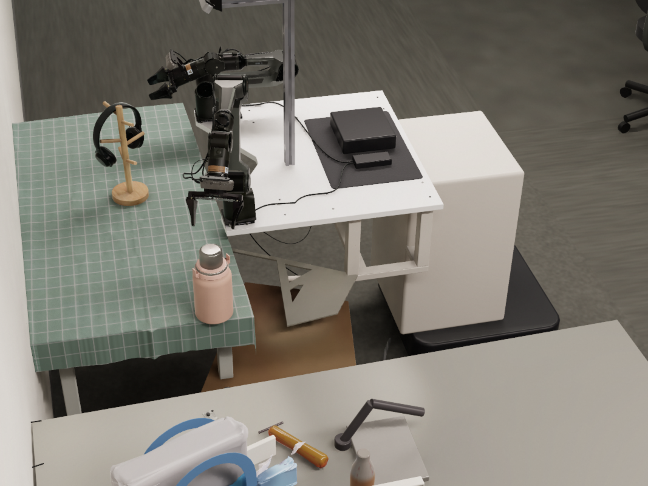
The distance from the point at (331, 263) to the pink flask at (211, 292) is 5.1 ft.
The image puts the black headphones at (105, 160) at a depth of 11.1 ft.
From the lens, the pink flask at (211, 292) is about 9.7 ft away.
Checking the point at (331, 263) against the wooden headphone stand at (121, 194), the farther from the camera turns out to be the point at (331, 263).
